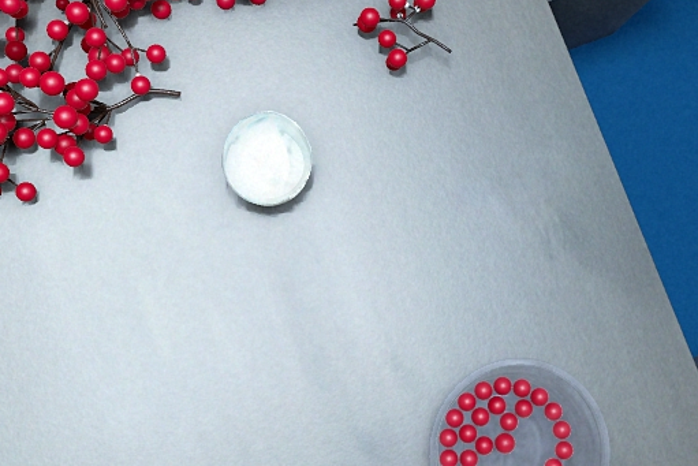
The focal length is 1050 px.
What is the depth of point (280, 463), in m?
0.699
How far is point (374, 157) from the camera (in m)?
0.741
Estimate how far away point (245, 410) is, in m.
0.701
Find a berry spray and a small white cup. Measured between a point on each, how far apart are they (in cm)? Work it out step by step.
Berry spray: pixel (77, 10), depth ~ 68.3 cm
Small white cup: pixel (264, 170), depth ~ 70.7 cm
Offset in the image plane ~ 15.7 cm
Depth offset = 70.7 - 68.3 = 2.4 cm
Distance = sqrt(offset in the image plane**2 + depth offset**2) = sqrt(15.7**2 + 2.4**2) = 15.9 cm
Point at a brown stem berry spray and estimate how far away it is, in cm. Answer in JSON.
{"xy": [368, 26], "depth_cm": 72.5}
